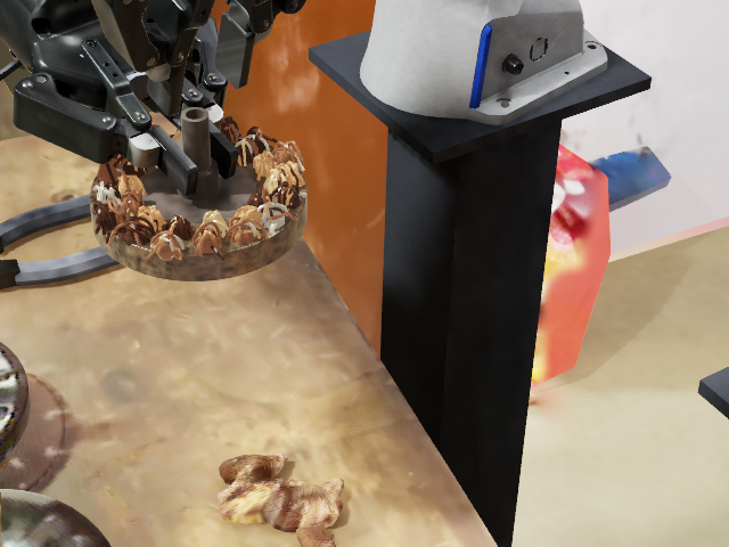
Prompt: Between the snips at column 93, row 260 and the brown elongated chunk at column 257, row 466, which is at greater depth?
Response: snips

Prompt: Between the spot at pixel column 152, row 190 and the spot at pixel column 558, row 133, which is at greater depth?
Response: spot at pixel column 558, row 133

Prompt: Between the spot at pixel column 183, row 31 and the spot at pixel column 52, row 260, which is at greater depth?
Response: spot at pixel column 52, row 260

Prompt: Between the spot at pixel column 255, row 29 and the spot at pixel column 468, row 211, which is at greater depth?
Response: spot at pixel column 468, row 211

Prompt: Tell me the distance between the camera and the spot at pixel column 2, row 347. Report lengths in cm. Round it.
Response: 99

